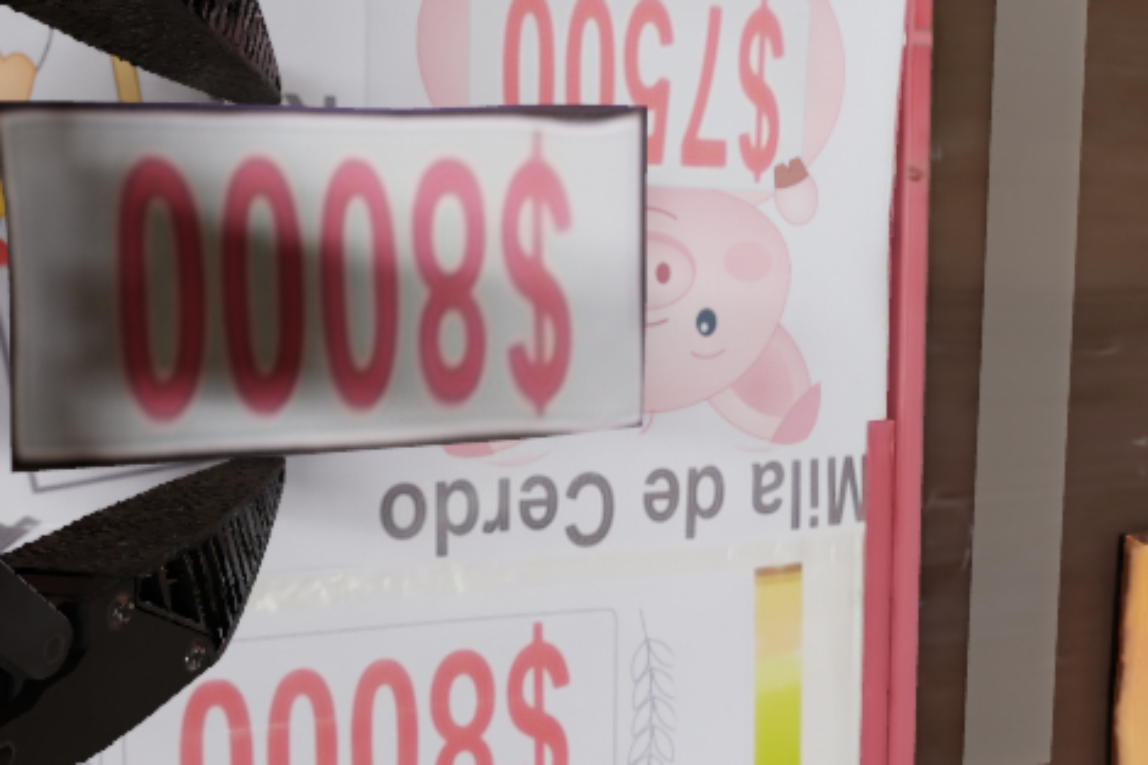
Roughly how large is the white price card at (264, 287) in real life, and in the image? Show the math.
Actual span ~ 15.2 cm
Endpoints: (10, 287), (646, 287)
Span in the image = 646 - 10 = 636 px
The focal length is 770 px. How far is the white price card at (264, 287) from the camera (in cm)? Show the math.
Distance = focal length * actual span / span in the image = 770 * 15.2 / 636 = 18.4 cm
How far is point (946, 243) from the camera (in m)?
0.344
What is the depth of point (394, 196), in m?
0.193
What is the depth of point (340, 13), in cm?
25.8
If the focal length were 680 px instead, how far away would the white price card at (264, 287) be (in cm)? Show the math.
Distance = focal length * actual span / span in the image = 680 * 15.2 / 636 = 16.3 cm
